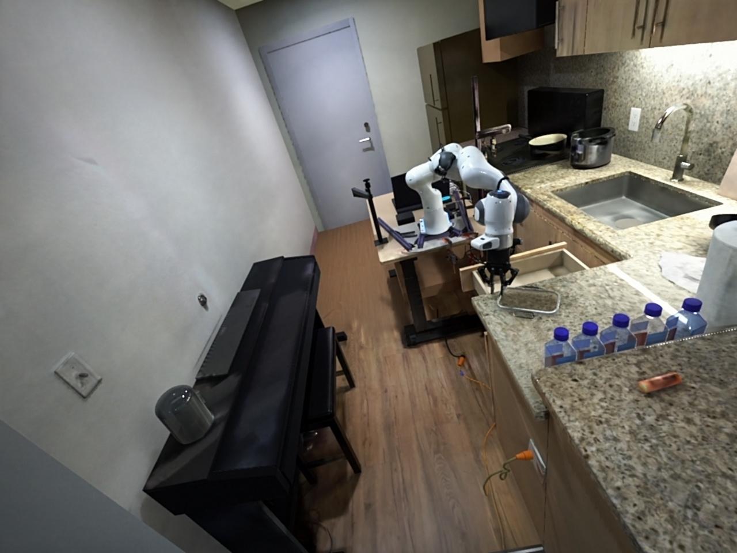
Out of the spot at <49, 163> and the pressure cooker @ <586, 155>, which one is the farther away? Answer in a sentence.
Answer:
Between the spot at <49, 163> and the pressure cooker @ <586, 155>, the greater distance from the camera belongs to the pressure cooker @ <586, 155>.
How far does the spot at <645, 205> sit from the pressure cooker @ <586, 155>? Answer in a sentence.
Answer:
Between the pressure cooker @ <586, 155> and the spot at <645, 205>, the distance is 0.40 metres.
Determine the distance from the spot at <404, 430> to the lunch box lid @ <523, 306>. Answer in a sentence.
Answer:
The straight-line distance between the spot at <404, 430> and the lunch box lid @ <523, 306> is 1.05 metres.
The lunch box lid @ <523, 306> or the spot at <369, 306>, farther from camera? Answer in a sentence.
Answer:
Of the lunch box lid @ <523, 306> and the spot at <369, 306>, the more distant from the viewpoint is the spot at <369, 306>.
